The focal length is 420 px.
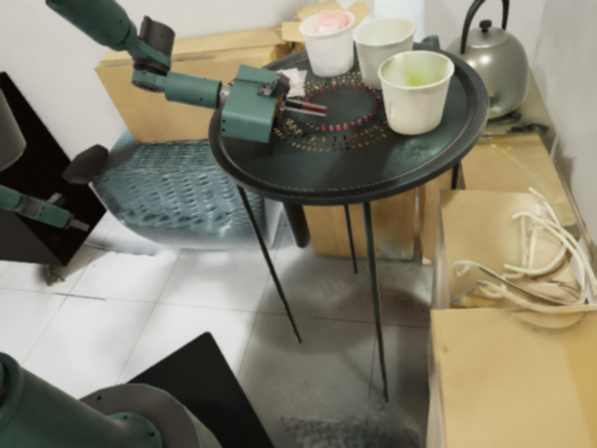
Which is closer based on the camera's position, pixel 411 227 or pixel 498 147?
pixel 498 147

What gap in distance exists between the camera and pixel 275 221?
1.597 m

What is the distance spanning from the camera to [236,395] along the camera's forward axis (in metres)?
1.242

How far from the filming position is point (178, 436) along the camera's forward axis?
0.921 meters

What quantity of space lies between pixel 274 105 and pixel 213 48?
0.676 meters

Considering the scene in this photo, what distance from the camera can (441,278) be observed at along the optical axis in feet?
2.401

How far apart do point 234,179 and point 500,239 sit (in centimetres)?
43.3

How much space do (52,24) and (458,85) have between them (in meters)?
1.280

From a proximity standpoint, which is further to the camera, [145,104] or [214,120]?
[145,104]

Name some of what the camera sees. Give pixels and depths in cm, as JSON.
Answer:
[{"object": "white cable", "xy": [572, 309], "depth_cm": 44.9}]

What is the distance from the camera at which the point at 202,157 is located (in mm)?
1366

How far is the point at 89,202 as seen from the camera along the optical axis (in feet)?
6.129

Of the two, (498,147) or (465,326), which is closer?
(465,326)

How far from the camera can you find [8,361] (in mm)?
638

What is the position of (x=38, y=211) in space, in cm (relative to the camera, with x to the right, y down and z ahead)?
(-59.7, -2.9, 96.6)

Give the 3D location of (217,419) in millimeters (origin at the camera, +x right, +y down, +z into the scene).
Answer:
(-231, 559, 1203)

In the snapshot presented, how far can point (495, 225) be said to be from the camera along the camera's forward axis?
69.1 cm

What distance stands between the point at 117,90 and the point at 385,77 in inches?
39.08
